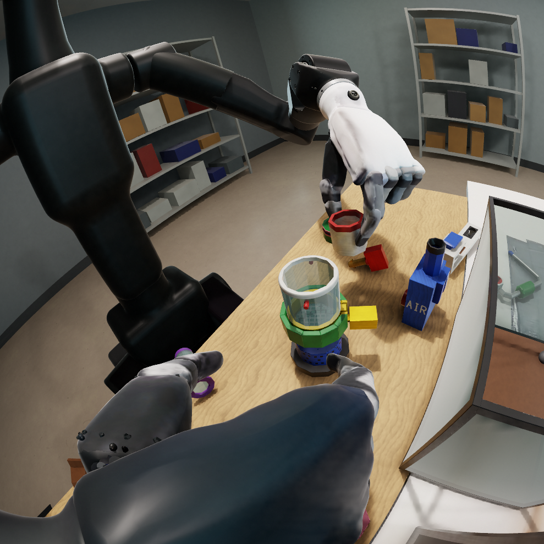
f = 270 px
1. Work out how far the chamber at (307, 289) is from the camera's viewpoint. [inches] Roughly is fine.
about 10 inches
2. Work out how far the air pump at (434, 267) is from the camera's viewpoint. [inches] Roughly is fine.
about 9 inches
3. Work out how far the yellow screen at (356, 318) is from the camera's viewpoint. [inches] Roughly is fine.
about 9 inches
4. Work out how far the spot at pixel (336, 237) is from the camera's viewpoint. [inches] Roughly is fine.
about 10 inches
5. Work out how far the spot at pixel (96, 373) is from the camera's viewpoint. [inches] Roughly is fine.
about 50 inches
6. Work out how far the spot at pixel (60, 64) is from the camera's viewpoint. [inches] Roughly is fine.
about 9 inches
